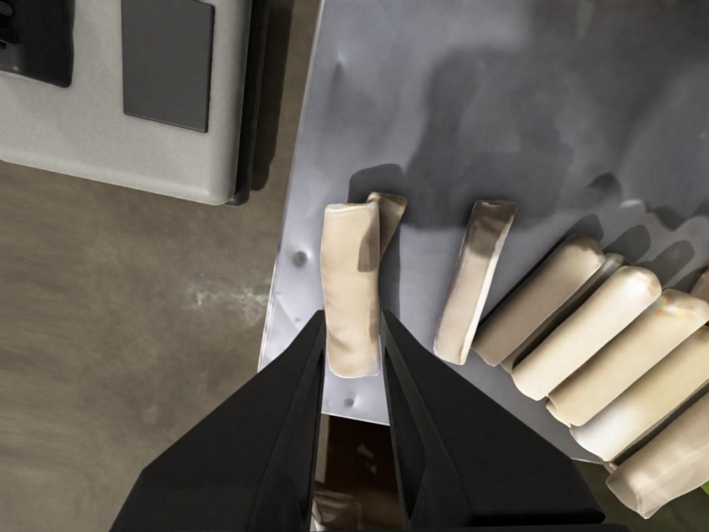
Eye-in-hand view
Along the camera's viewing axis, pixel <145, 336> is 35.3 inches out.
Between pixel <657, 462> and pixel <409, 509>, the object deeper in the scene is pixel <657, 462>.
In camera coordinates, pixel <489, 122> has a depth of 6.1 inches.
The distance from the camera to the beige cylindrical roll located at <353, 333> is 6.1 inches.
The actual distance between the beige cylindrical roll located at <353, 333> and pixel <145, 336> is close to 39.6 inches.
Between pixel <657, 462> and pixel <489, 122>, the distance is 8.3 inches.
